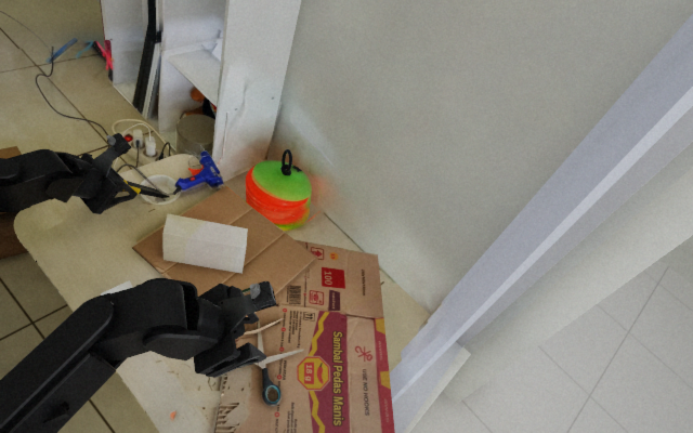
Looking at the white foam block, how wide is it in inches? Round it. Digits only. 3
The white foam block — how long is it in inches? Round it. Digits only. 6
